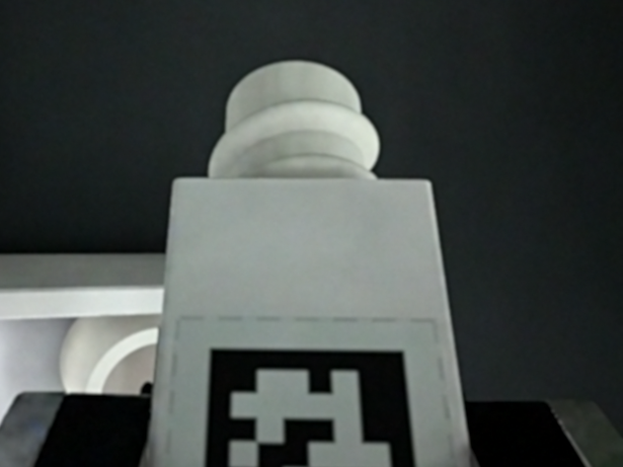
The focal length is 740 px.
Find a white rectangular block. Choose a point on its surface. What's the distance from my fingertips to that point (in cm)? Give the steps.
Where the fingertips would meet: pixel (299, 447), depth ≈ 8.2 cm
White rectangular block: pixel (335, 276), depth ≈ 7.9 cm
Forward = object depth - fingertip depth = 7.9 - 8.2 = -0.3 cm
Right of the fingertips ≈ 0.4 cm
Down from the fingertips ≈ -1.9 cm
Distance = sqrt(forward^2 + right^2 + down^2) = sqrt((-0.3)^2 + 0.4^2 + (-1.9)^2) = 2.0 cm
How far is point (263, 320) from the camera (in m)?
0.08
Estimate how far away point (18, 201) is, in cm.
17.2
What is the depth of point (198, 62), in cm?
18.1
